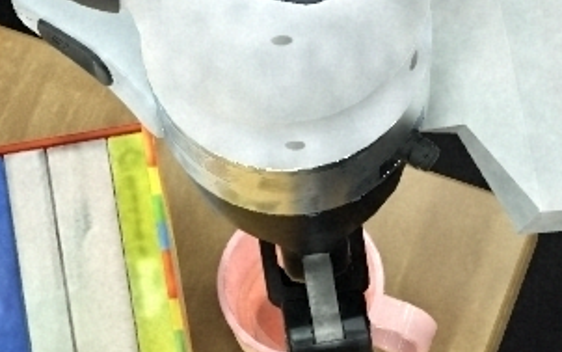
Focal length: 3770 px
camera-to-point x=179, y=69 distance (meters)	1.07
the board book at x=69, y=176 distance from lens (meters)	1.39
point x=352, y=136 → the board book at x=69, y=176 length (meters)	0.29
dist point x=179, y=69 to point x=231, y=297 (meters)	0.35
nearest to cam (point x=514, y=185|point x=419, y=237)	point x=514, y=185
point x=352, y=136 z-depth (meters)	1.11
